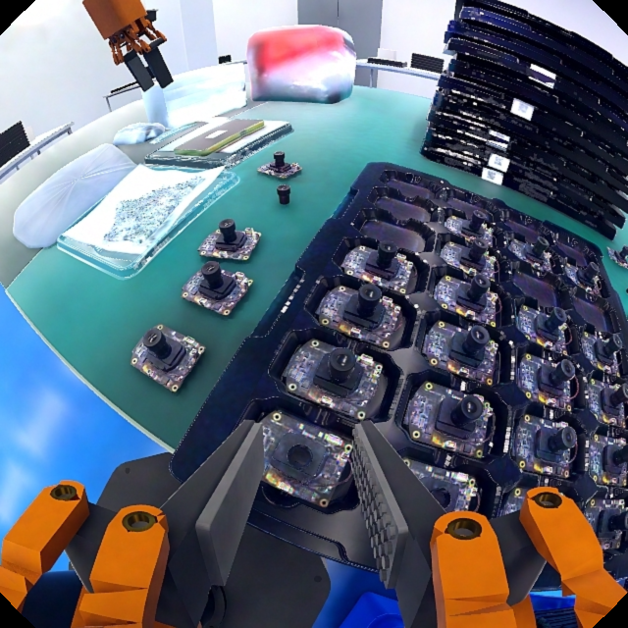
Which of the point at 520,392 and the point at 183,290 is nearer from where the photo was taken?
the point at 520,392

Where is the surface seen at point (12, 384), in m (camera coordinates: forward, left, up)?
(0.889, 1.588, -0.369)

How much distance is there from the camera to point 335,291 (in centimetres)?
20.9

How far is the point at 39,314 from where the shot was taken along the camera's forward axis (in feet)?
0.694

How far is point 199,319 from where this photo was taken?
0.208m

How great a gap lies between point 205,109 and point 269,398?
726 millimetres

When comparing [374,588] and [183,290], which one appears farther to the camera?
[374,588]

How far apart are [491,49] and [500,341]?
0.379m

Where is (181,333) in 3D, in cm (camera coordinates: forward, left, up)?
(20.0, 9.9, -1.4)

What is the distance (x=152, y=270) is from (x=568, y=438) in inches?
13.92

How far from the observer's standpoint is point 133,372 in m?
0.180

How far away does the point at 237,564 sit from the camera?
34.5 cm

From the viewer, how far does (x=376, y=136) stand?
0.452m

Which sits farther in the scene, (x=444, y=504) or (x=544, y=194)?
(x=544, y=194)

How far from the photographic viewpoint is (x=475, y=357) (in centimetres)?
17.1

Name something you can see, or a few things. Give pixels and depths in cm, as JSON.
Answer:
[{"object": "clear tray", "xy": [97, 249], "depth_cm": 25.9}]

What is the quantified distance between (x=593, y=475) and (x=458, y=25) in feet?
1.662

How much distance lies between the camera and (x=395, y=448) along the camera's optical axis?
0.138m
